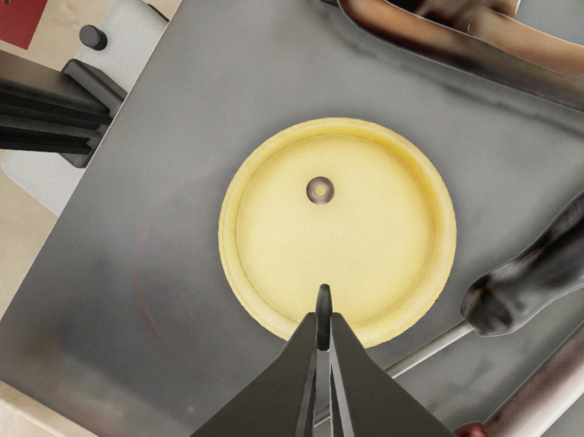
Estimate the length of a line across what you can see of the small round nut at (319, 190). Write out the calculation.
True size ≈ 1.2 cm
Edges: (310, 200), (330, 180)
Apparent size = √((330 - 310)² + (200 - 180)²) = 28 px
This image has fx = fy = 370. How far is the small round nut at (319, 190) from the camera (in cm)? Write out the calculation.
Depth = focal length × true size / apparent size = 370 × 1.2 / 28 = 15.9 cm
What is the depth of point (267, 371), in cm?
7.2
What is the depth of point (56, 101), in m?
0.539
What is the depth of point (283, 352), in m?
0.082
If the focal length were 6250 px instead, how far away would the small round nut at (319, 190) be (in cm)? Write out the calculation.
Depth = focal length × true size / apparent size = 6250 × 1.2 / 28 = 267.9 cm
